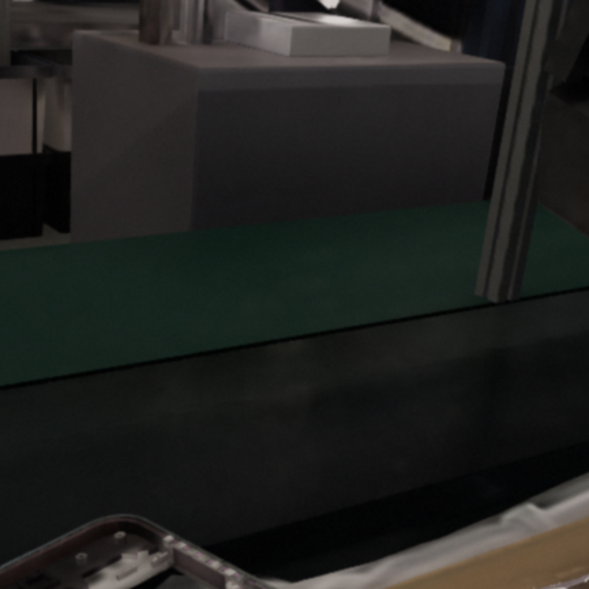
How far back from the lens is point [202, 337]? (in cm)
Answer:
The camera is 118.7 cm from point [202, 337].
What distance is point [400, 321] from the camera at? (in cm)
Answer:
Around 130.7 cm.
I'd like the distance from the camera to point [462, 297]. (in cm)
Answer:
Roughly 139.9 cm from the viewpoint.
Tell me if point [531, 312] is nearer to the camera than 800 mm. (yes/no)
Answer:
no
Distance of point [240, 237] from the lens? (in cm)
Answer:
About 156.7 cm.
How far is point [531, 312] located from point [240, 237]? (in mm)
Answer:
Looks like 422 mm.
